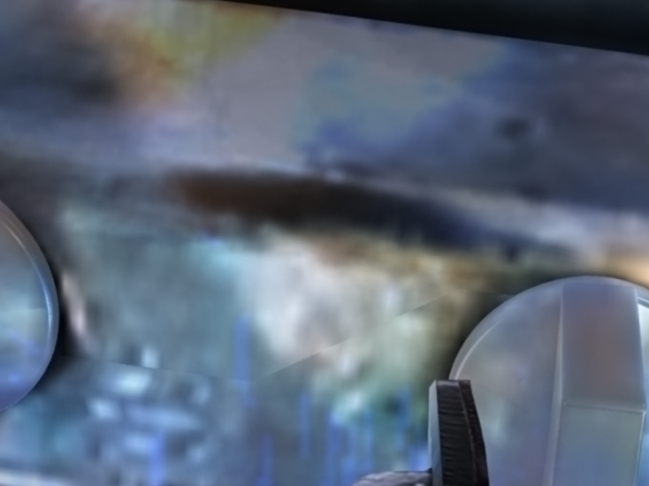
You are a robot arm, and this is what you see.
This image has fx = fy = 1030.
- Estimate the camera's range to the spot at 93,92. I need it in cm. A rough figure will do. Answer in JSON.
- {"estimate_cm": 20}
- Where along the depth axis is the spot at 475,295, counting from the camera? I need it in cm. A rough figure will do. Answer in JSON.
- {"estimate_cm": 18}
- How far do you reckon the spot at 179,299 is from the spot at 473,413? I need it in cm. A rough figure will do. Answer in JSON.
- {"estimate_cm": 7}
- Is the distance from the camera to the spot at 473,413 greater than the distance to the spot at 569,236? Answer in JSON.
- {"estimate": false}
